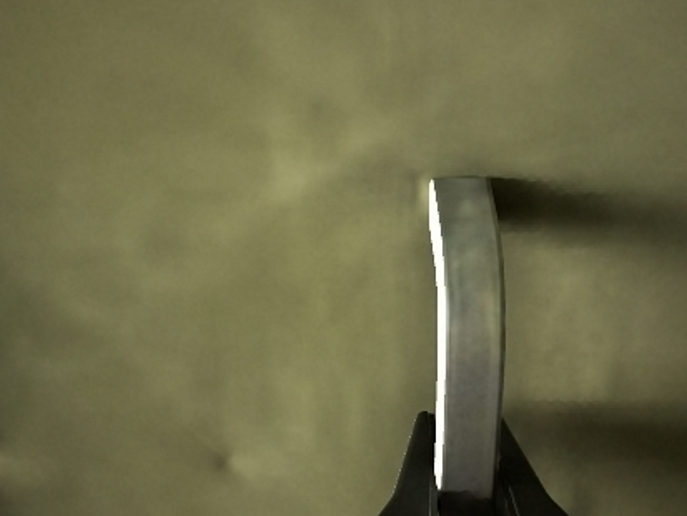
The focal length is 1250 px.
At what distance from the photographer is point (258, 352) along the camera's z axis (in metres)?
0.22

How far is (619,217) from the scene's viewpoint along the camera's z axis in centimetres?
20.4

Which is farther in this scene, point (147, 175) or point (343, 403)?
point (343, 403)

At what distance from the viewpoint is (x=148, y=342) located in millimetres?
215

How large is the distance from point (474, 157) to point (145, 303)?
0.199ft

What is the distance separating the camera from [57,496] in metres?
0.23

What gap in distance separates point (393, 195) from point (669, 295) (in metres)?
0.05

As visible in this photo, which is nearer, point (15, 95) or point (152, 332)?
point (15, 95)

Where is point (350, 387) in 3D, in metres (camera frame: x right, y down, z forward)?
(0.001, 0.023, 0.221)

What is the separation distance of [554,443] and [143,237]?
8.4 cm

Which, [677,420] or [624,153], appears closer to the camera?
[624,153]

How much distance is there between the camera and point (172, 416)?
22.3 cm

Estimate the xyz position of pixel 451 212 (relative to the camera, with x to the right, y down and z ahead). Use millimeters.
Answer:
(16, -7, 190)

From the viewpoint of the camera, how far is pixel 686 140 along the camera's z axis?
0.20 meters

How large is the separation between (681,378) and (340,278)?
2.53 inches

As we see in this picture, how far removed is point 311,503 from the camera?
0.769 ft

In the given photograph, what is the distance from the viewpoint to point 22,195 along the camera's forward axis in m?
0.20

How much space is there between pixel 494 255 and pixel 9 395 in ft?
0.30

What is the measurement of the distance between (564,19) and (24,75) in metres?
0.08

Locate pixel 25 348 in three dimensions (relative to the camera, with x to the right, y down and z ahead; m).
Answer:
(-0.054, 0.016, 0.215)

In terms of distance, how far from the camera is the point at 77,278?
209mm
